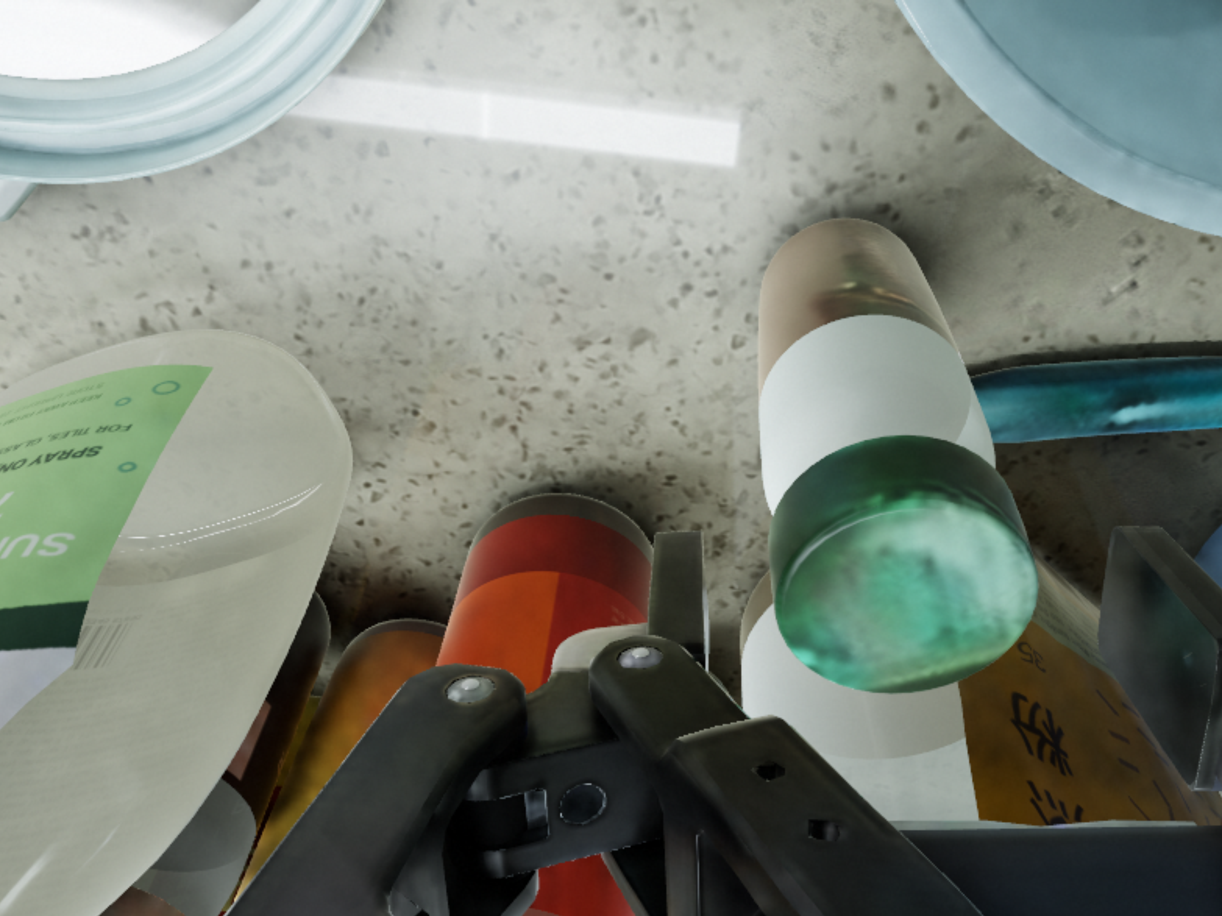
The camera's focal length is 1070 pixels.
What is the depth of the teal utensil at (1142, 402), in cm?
26.4
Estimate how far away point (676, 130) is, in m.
0.235
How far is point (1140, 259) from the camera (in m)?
0.251
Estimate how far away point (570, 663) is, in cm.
13.0
